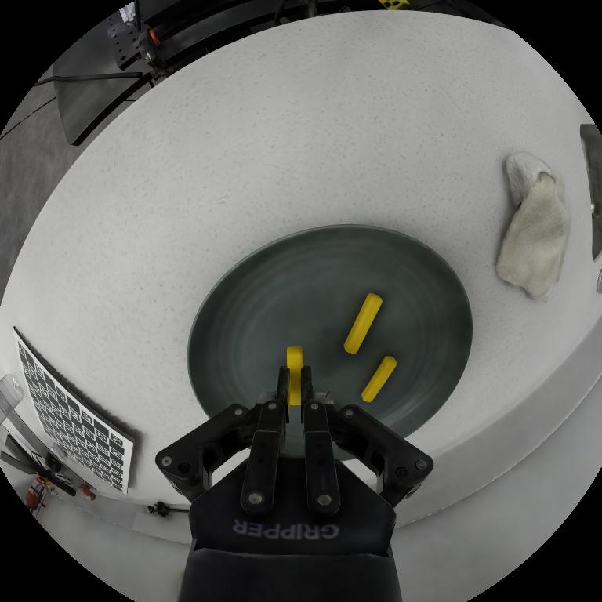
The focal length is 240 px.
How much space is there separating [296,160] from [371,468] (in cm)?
19.9

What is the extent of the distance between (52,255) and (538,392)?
2.629 feet

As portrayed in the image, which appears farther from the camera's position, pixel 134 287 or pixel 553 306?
pixel 553 306

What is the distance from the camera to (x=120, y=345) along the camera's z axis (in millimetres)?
198

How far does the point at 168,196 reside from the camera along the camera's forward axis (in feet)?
0.495

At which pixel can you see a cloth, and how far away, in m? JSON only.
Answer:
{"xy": [540, 212], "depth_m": 0.126}

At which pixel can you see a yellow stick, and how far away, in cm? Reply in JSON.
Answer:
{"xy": [368, 309], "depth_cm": 17.6}

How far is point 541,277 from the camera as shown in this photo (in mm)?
170

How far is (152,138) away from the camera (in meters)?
0.130

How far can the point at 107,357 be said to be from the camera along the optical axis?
0.668ft

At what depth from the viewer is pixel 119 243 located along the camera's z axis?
0.525ft

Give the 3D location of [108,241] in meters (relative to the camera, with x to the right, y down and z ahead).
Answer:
(-0.172, -0.054, 0.158)

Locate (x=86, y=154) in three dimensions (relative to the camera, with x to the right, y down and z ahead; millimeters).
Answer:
(-199, -136, 123)

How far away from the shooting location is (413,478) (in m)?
0.071

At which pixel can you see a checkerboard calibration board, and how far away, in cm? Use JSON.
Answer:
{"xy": [81, 427], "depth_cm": 23.5}

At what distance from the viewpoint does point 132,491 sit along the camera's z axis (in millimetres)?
372

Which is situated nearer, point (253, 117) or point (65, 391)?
point (253, 117)

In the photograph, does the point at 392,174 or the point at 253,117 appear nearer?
the point at 253,117

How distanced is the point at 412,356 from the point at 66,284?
37.8cm

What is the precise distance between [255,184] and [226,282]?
73mm
